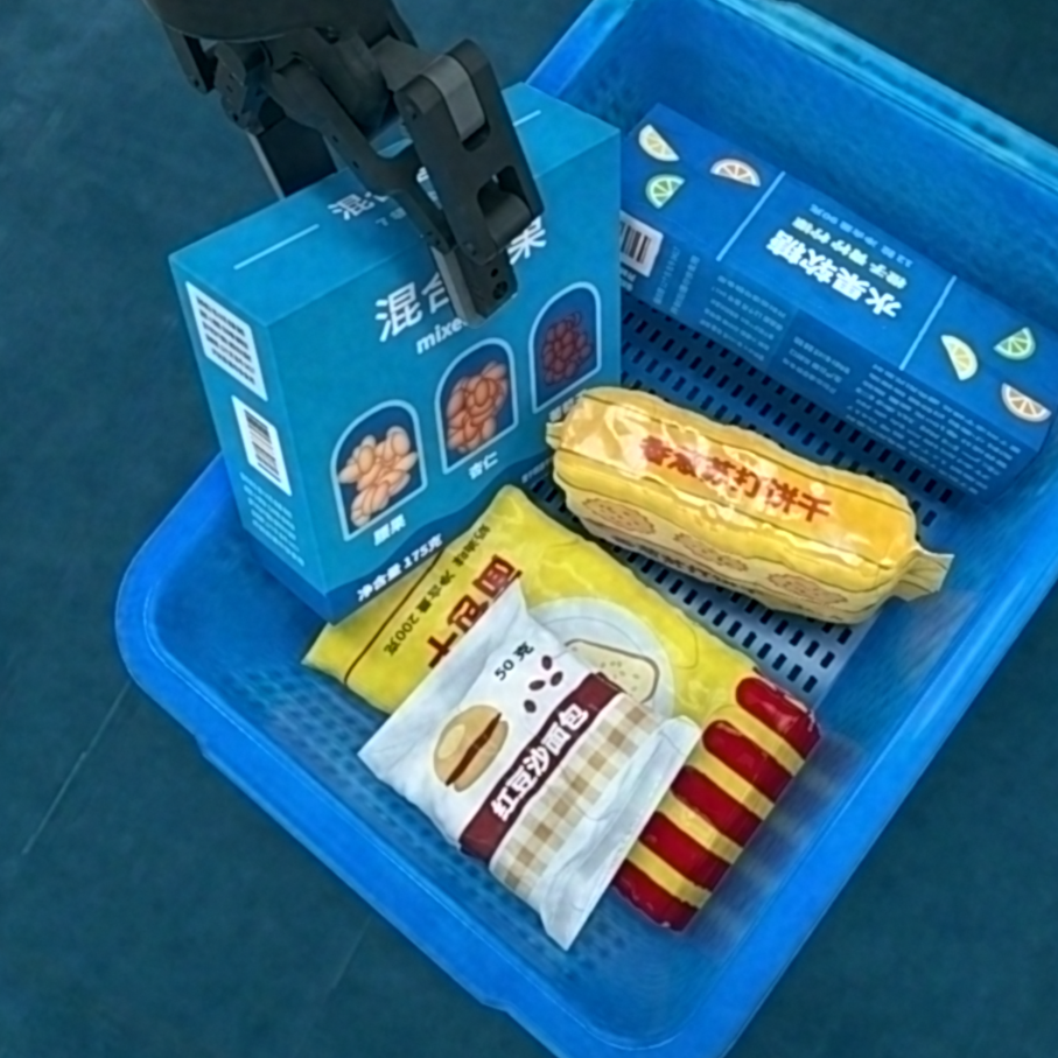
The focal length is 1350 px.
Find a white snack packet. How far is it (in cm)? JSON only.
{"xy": [570, 813], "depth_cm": 45.7}
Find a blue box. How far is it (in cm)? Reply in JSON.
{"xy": [758, 226], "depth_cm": 52.6}
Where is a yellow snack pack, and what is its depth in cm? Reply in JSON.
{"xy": [793, 560], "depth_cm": 47.4}
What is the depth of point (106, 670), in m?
0.594
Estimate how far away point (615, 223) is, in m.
0.505
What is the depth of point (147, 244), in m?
0.655
